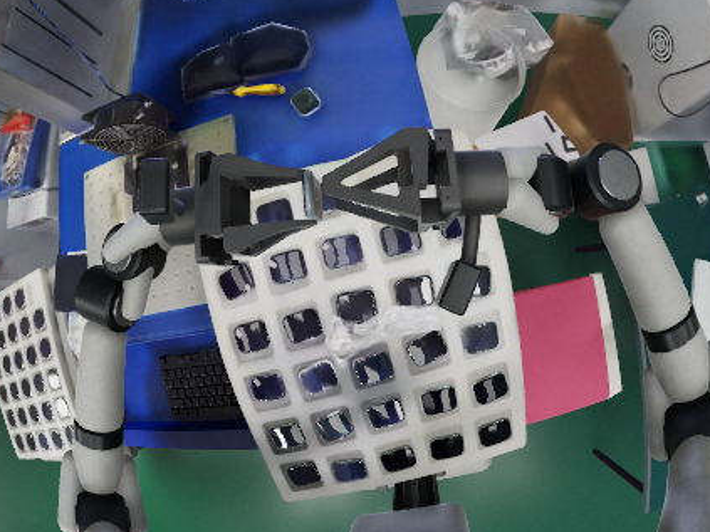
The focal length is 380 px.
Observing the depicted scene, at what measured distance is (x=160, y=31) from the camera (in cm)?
58.5

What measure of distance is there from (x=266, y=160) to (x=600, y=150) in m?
0.438

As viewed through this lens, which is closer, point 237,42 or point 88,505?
point 88,505

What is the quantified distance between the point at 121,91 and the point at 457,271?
68.5cm

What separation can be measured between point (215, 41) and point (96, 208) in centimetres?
36.7

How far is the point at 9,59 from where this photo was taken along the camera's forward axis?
0.333m

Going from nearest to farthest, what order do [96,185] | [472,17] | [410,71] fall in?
[410,71]
[96,185]
[472,17]

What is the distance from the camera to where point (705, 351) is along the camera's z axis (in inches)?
9.79

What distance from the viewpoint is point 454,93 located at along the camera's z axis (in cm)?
71.2

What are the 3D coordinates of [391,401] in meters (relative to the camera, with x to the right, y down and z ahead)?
(0.049, 0.180, 0.479)

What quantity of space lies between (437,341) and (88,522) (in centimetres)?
48.3

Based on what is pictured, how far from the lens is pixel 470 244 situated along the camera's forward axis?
29.9cm

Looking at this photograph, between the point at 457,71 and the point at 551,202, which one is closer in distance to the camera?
the point at 551,202

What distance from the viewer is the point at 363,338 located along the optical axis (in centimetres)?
46.3

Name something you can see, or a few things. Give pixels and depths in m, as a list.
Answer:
- white tray (380,272): 0.464 m
- clear plastic bag (526,41): 0.663 m
- black fan (135,119): 0.443 m

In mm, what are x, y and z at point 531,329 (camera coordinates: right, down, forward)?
(396, 140, 779)

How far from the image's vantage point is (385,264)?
1.522 ft

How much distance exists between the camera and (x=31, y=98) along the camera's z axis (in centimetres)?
41.4
